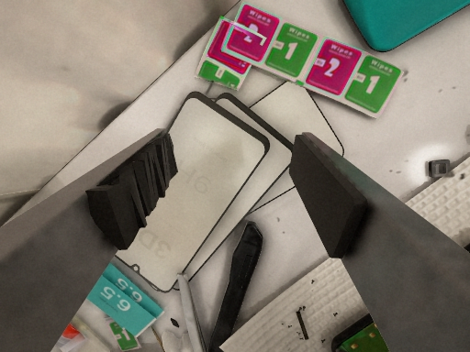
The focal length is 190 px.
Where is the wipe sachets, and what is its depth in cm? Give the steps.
Location: (222, 65)
Edge pixels: (206, 45), (251, 65)
Size in pixels = √((251 - 206)² + (65 - 45)²) = 49 px
Actual size ≈ 3.6 cm
Distance = focal length · actual size / size in pixels = 190 · 3.6 / 49 = 14.0 cm
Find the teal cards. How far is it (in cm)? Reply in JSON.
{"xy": [113, 300], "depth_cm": 17.0}
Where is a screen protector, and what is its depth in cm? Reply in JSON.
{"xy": [274, 159], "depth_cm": 13.3}
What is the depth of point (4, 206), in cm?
19.5
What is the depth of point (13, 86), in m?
0.105
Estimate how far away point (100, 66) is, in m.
0.116
